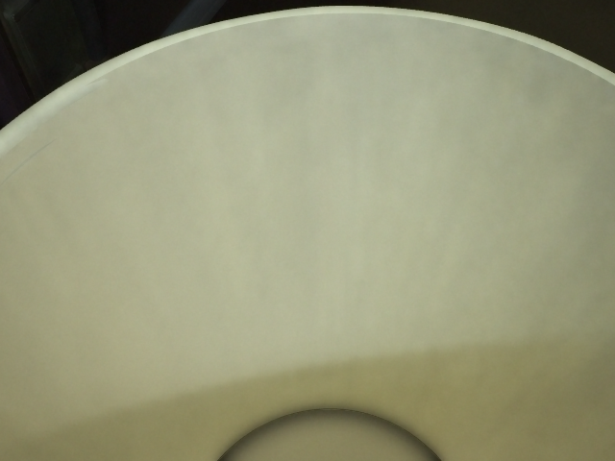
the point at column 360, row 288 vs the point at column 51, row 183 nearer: the point at column 51, row 183
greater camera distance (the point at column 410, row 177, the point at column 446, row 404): the point at column 446, row 404
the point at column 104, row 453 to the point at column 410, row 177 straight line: 6.4 centimetres
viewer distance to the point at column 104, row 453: 11.8 centimetres
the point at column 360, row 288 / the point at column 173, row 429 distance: 4.4 centimetres
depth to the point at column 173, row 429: 13.9 centimetres
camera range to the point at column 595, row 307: 9.9 centimetres
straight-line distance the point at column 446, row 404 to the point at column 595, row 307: 5.4 centimetres
